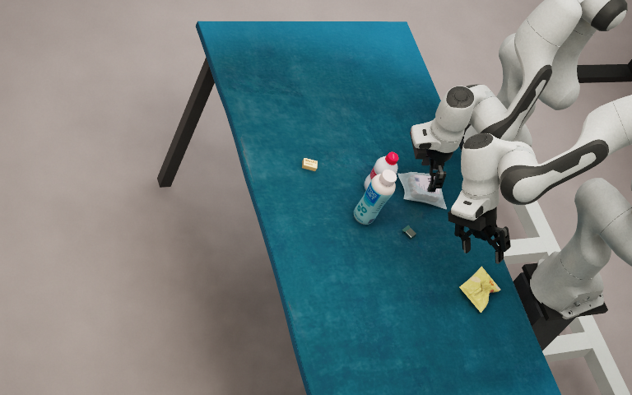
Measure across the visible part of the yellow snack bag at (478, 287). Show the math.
True size ≈ 7.0 cm
Opposite edges: (470, 278), (488, 297)
Apparent size = √((488 − 470)² + (297 − 278)²) = 26 px
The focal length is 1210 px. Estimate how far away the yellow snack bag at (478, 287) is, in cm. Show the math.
Depth = focal length × true size ÷ apparent size = 1210 × 7.0 ÷ 26 = 325.8 cm
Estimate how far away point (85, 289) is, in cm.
366.7
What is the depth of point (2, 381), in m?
3.403
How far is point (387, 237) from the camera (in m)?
3.234
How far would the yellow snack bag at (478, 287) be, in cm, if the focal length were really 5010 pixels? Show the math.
Depth = focal length × true size ÷ apparent size = 5010 × 7.0 ÷ 26 = 1348.8 cm
